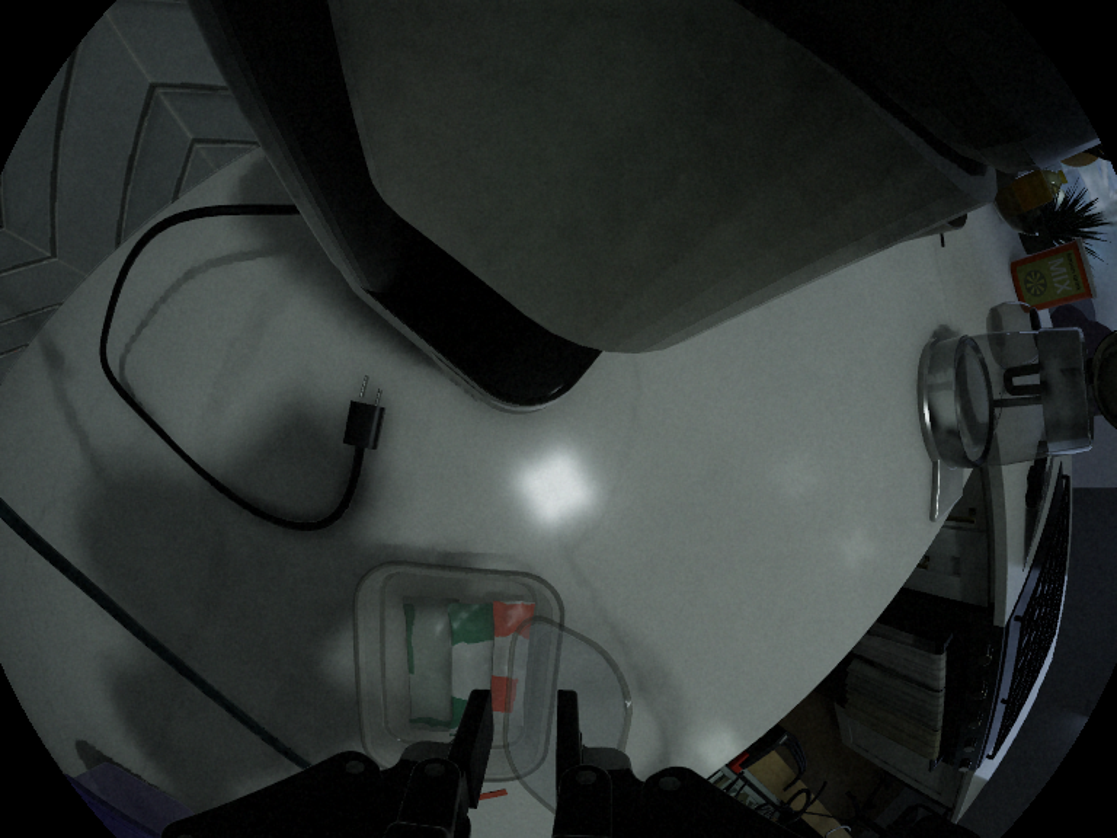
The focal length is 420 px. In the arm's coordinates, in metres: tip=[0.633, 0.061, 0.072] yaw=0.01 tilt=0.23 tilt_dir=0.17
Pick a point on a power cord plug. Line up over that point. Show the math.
Power cord plug: pixel (365, 425)
Spot straight below the gripper: (497, 608)
Error right in the image ~ -0.072 m
Error up in the image ~ 0.100 m
Image right, in the arm's axes = (cos(yaw), sin(yaw)) = (cos(0.01), sin(0.01)) = (1.000, 0.010)
Image up, in the arm's axes = (-sin(yaw), cos(yaw)) = (-0.010, 1.000)
Move = error right * image right + error up * image up = -0.072 * (1.000, 0.010) + 0.100 * (-0.010, 1.000) = (-0.073, 0.099) m
Target = tip + move = (0.633, 0.061) + (-0.073, 0.099) = (0.560, 0.160) m
Distance to move = sqrt((-0.073)**2 + 0.099**2) = 0.123 m
Lined up before the move (within 0.02 m)? 0.123 >= 0.02, so no
